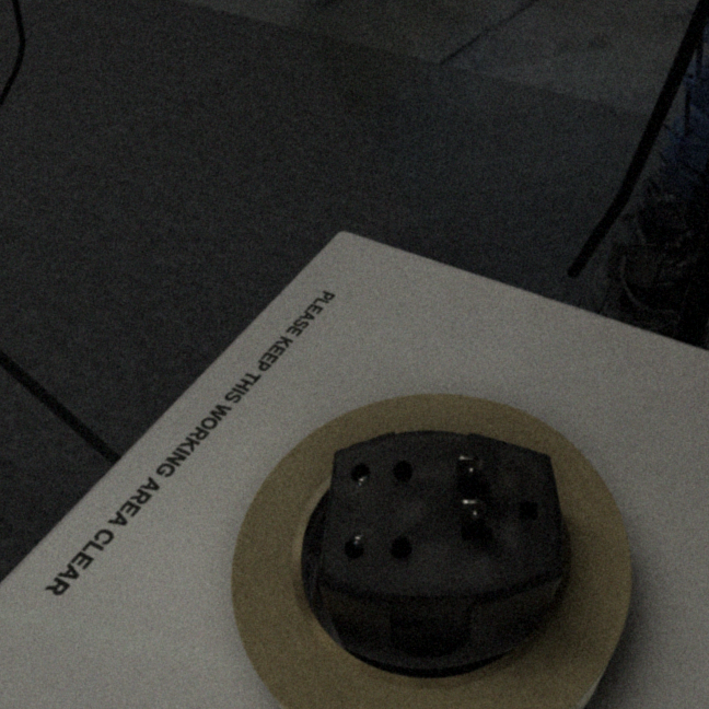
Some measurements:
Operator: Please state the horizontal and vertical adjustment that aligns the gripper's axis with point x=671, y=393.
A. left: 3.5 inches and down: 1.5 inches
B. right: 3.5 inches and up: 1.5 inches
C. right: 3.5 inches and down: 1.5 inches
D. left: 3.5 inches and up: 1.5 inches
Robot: C
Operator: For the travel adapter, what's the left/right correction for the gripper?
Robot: Right: 0.5 inches.
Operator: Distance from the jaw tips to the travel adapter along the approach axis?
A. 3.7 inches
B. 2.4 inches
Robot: A
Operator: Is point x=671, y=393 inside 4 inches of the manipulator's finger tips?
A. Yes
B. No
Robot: B
